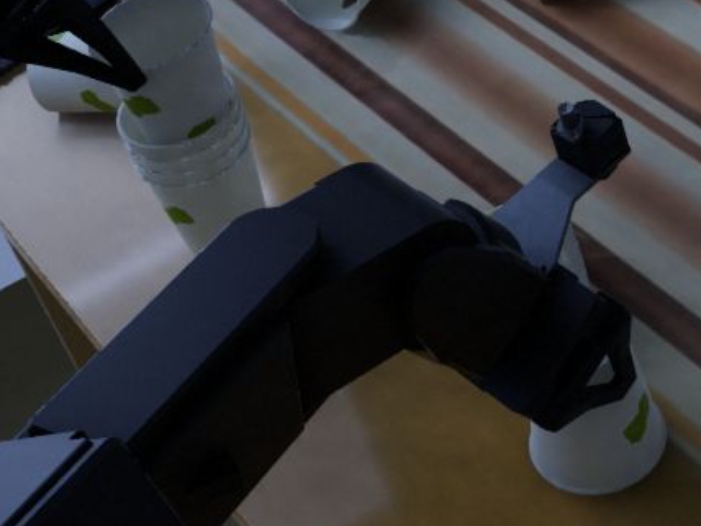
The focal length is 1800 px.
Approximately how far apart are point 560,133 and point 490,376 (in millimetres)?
115

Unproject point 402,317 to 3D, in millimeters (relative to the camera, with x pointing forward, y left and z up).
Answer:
(753, -22, -23)

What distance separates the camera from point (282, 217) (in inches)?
29.02

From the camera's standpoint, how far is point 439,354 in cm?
77.4

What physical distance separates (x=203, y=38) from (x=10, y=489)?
0.444 metres

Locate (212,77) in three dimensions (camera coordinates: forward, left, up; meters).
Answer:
(1.026, 0.078, 0.105)

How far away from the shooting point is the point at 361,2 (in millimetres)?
1228

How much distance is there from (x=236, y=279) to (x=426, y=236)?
0.086m

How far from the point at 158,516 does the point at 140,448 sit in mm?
39

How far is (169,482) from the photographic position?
66.1 cm

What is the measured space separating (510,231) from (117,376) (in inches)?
8.66

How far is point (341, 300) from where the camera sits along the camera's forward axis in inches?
28.73

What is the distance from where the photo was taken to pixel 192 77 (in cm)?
101.2

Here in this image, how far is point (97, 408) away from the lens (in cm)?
66.1

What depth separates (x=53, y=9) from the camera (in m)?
0.945

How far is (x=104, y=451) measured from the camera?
609mm

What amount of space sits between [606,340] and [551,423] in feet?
0.151

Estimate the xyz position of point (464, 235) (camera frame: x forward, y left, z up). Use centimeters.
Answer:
(76.0, -4.8, 1.2)

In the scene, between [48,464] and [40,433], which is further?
[40,433]
